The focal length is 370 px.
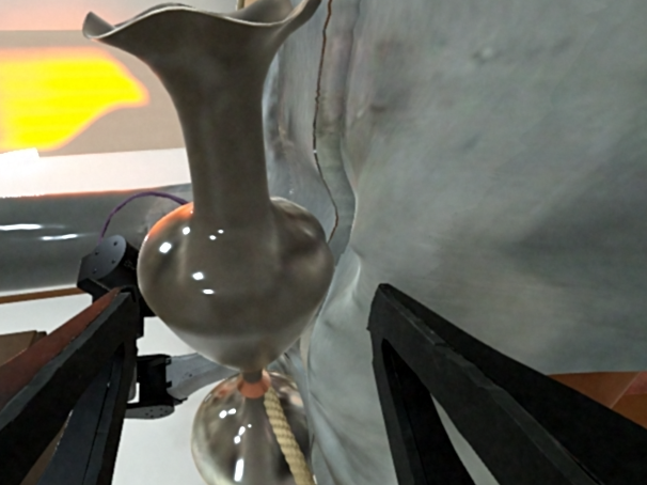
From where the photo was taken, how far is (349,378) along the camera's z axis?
0.142m

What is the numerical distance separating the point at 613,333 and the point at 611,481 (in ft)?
0.227

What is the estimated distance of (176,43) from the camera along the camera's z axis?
91 mm

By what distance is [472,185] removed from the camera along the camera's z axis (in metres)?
0.093

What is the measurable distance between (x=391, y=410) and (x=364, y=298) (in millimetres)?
38

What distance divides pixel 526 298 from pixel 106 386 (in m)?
0.102

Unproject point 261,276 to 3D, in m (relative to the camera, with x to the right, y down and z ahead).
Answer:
(-0.025, 0.011, 0.134)

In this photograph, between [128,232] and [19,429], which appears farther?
[128,232]

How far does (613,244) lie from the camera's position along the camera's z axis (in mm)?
87

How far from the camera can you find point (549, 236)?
9.0 centimetres

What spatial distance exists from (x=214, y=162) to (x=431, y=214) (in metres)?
0.074

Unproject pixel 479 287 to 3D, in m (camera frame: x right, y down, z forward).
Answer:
(0.037, 0.010, 0.105)

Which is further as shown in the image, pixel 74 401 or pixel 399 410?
pixel 399 410

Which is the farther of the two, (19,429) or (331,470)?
(331,470)

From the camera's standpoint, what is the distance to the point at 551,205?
8.8 centimetres

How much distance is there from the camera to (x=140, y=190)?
3.184ft

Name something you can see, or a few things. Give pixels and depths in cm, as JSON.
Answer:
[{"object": "vase", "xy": [247, 276], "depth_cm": 13.3}]

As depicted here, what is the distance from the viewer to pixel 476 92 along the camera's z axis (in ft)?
0.304
